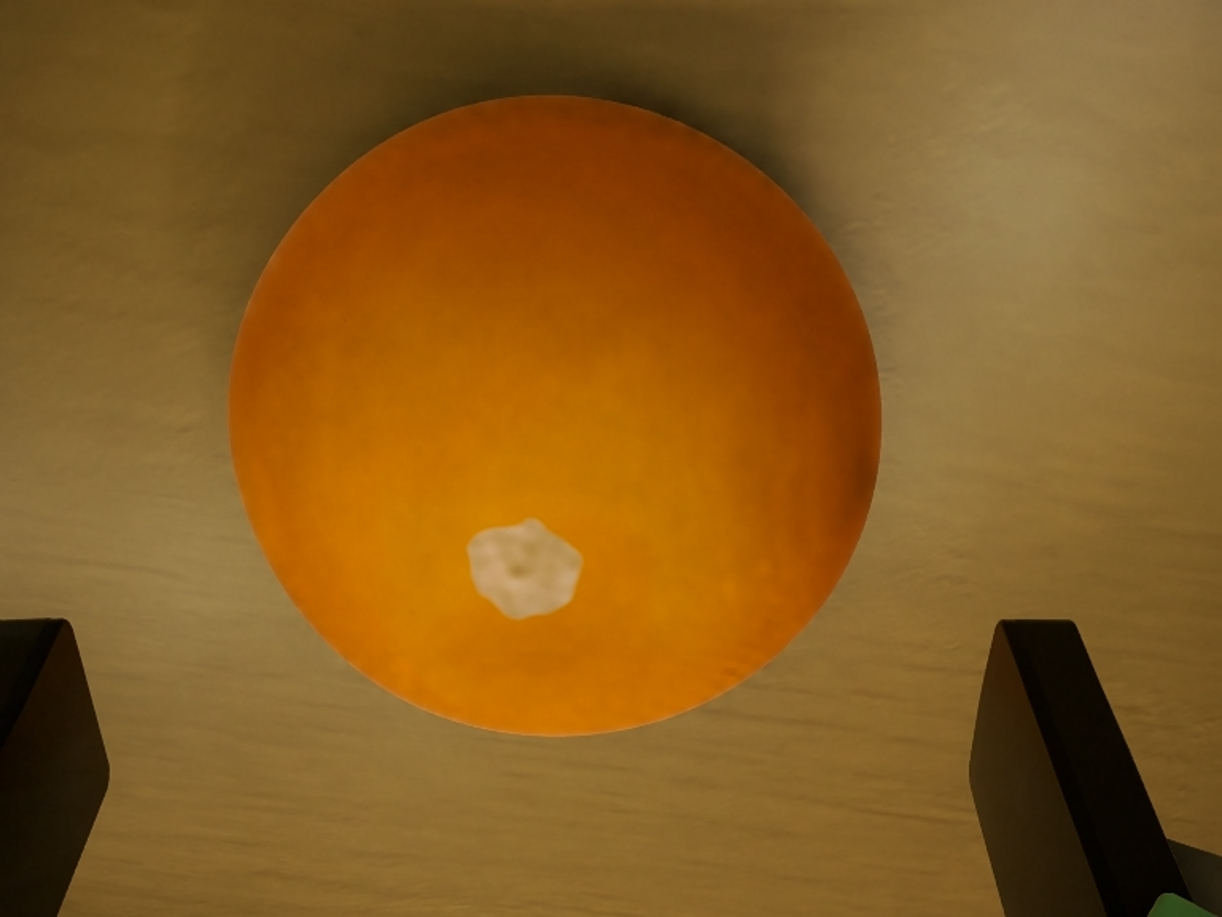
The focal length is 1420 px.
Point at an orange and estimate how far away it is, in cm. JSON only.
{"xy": [643, 373], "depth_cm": 13.6}
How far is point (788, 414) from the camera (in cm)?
14.3
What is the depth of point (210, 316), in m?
0.19
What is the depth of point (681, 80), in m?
0.17
